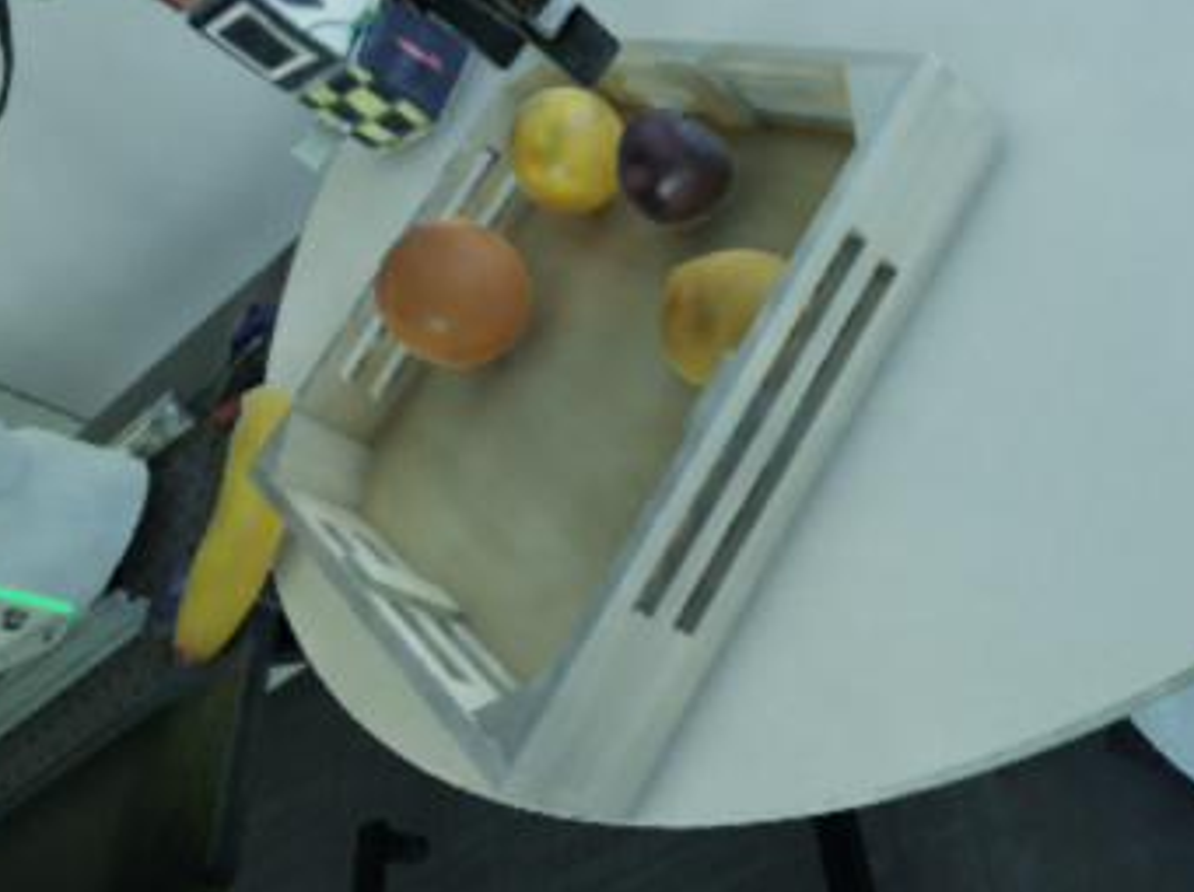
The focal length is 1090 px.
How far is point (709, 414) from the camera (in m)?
0.356
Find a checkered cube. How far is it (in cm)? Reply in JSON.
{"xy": [379, 78], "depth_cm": 73.4}
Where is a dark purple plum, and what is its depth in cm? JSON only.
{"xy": [698, 180], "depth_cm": 46.6}
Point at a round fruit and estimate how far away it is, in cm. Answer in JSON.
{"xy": [558, 134], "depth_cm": 52.1}
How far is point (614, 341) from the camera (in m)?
0.498
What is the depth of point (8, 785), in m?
0.814
